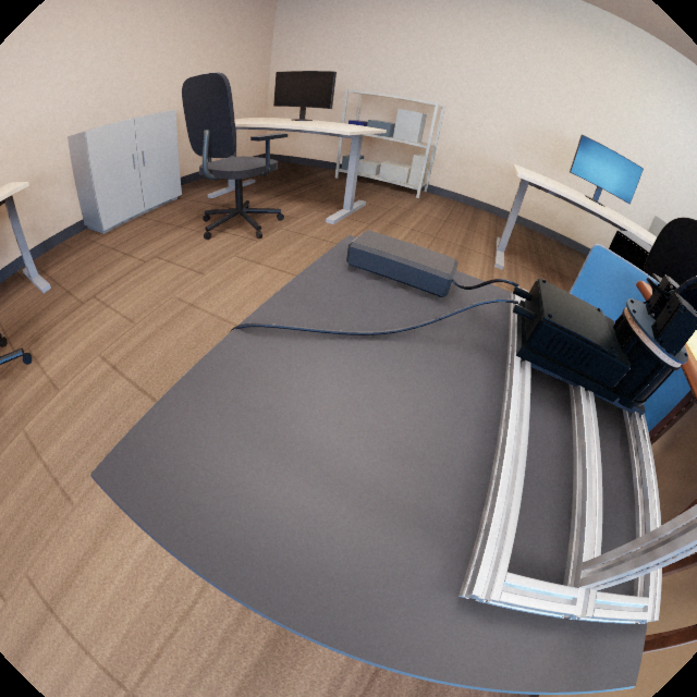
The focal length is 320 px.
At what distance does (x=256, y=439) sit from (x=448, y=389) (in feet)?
0.559

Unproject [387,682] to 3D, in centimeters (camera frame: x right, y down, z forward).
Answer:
(9.7, 84.0, 48.0)

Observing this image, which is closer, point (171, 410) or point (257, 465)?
point (257, 465)

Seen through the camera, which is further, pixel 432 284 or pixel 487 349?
pixel 432 284

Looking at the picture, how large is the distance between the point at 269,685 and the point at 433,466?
0.813m

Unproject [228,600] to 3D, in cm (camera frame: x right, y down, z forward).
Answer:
(-31.3, 65.5, 60.4)

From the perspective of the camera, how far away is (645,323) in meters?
0.222

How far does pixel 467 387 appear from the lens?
282 mm

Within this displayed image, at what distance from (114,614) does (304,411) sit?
0.934 meters

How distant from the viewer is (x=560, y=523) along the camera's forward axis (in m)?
0.186

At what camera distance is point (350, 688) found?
0.463 meters

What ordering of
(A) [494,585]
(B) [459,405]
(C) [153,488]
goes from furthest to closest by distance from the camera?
(B) [459,405]
(C) [153,488]
(A) [494,585]

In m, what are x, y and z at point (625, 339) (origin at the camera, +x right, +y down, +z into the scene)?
(0.289, -0.010, 0.243)

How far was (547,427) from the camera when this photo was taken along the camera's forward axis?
0.255 metres

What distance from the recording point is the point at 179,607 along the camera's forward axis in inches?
21.89

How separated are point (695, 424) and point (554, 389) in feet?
2.126

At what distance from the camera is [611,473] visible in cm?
21.8

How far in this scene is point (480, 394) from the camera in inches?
10.91

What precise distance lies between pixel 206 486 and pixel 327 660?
76.1 centimetres

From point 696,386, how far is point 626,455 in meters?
0.182

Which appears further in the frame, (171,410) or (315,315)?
(315,315)

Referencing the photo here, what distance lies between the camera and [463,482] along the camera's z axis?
21.2 cm

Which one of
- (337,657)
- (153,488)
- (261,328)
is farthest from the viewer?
(337,657)
